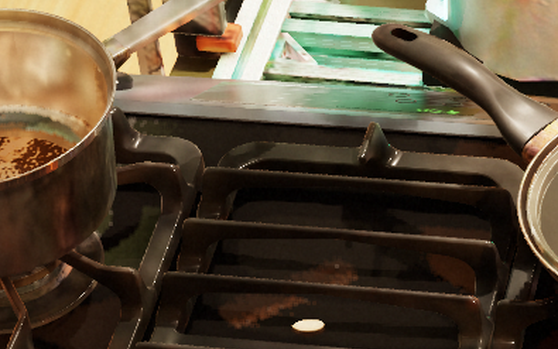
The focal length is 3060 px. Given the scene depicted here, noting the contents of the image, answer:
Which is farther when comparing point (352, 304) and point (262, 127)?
point (262, 127)

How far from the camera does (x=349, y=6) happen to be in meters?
2.370

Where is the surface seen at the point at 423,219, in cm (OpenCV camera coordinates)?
(9.4, 3.0, 200.5)

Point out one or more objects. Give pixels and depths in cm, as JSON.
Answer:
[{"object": "dark pan", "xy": [538, 126], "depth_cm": 191.4}]

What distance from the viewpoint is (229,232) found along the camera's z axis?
76.46 inches

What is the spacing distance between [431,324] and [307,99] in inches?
10.88

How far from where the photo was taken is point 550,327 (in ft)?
6.280

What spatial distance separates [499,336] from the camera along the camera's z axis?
73.45 inches

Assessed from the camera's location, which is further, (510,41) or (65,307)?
(510,41)

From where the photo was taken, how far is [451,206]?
2.011 metres

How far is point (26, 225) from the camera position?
6.196 ft

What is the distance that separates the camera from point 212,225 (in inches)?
76.45

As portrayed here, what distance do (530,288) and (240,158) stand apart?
236 mm

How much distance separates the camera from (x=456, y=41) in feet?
7.480

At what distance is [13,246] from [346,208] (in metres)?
0.245

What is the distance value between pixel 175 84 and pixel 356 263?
287 mm

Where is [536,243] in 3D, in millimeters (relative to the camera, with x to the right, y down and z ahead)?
(155, 42, 1848)

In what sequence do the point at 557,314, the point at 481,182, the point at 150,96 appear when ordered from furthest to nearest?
the point at 150,96 > the point at 481,182 > the point at 557,314
